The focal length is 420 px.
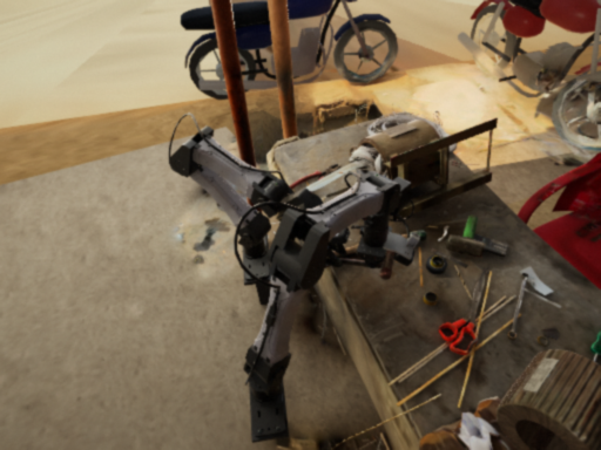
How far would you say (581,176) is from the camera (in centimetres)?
164.5

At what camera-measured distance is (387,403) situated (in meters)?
1.06

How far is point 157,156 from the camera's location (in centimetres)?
206.1

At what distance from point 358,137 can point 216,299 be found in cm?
81.8

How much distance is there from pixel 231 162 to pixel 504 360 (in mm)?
803

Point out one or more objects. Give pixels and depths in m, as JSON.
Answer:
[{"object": "green handled mallet", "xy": [458, 243], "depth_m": 1.193}, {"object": "red-handled scissors", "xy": [473, 313], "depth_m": 1.075}, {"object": "crumpled white paper", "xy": [474, 427], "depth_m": 0.872}, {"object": "motor housing", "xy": [424, 147], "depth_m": 1.183}]

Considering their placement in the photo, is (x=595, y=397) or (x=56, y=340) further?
(x=56, y=340)

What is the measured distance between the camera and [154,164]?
2.02m

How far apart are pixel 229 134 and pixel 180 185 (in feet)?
1.39

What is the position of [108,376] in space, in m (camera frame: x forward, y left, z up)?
(1.305, 0.597, -0.473)

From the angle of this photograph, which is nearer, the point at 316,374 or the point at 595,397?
the point at 595,397

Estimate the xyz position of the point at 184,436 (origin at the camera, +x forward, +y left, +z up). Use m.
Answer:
(1.171, 0.323, -0.592)

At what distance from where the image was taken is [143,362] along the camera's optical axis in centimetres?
132.8

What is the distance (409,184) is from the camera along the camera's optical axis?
0.94 meters

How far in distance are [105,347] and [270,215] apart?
0.79m

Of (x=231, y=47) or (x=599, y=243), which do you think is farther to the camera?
(x=599, y=243)

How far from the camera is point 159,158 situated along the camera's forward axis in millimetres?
2047

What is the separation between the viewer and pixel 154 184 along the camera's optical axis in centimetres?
191.4
